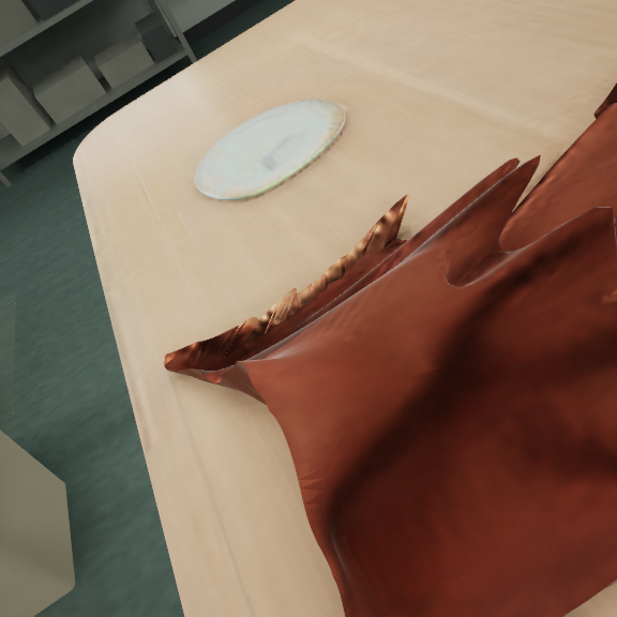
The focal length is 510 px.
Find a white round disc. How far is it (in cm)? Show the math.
Location: (256, 148)
Opposite edges: (199, 190), (340, 106)
Size in pixels = sqrt((340 - 199)^2 + (190 - 106)^2) = 164 px
Physical size: about 8.2 cm
Distance from the camera = focal length * physical size / size in pixels = 510 * 8.2 / 164 = 25.5 cm
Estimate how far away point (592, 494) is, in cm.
8.2
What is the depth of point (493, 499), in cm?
8.7
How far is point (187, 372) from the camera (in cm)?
16.7
